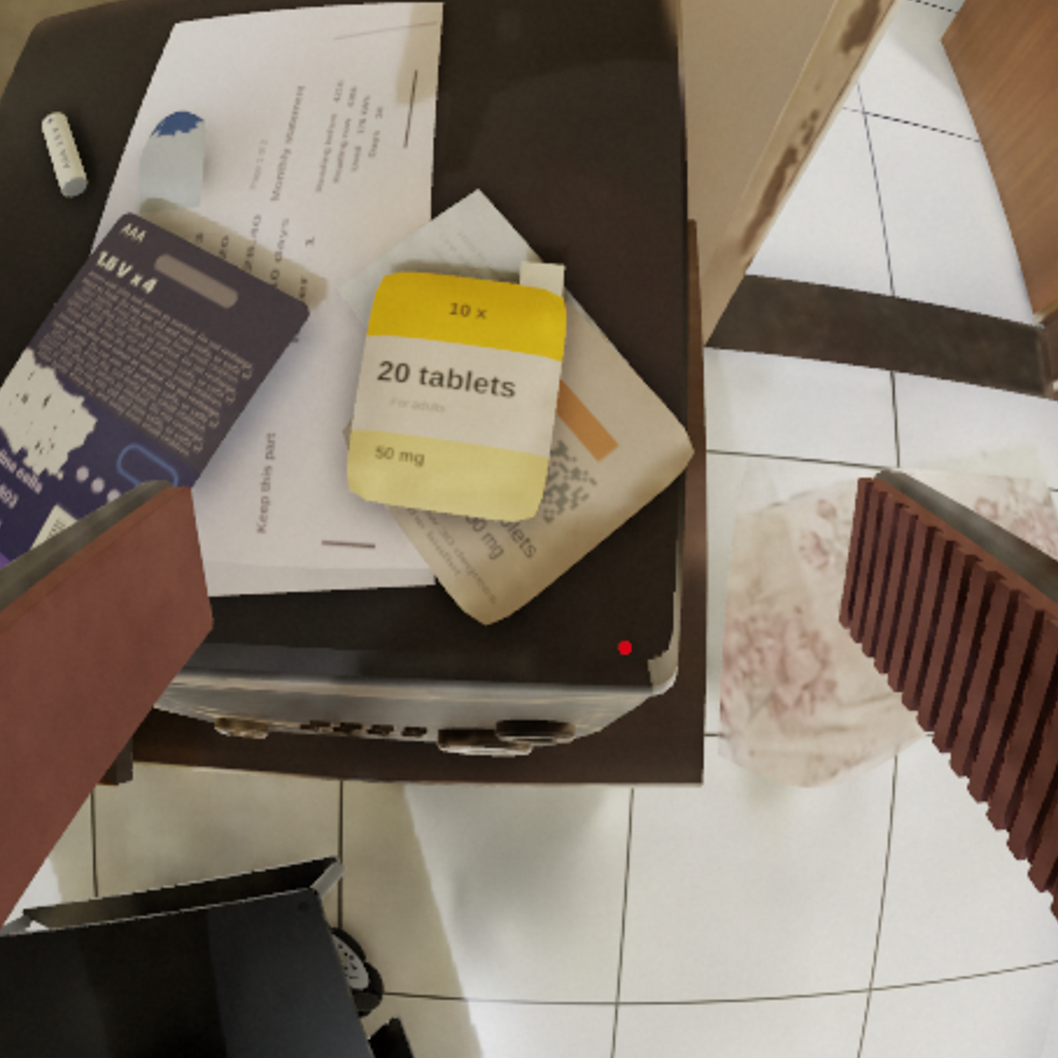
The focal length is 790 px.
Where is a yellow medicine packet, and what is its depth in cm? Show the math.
Location: (485, 376)
Edges: (361, 369), (556, 396)
Size in the image = √((556 - 361)² + (396 - 369)²) = 197 px
Physical size ≈ 5.7 cm
Distance from the camera = focal length × physical size / size in the image = 790 × 5.7 / 197 = 22.9 cm
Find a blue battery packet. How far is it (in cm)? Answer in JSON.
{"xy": [99, 413], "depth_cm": 21.2}
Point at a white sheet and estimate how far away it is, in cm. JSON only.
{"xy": [259, 581], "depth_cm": 22.1}
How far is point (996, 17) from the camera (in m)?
1.036
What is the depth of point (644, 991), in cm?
111.0
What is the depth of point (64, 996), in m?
0.787
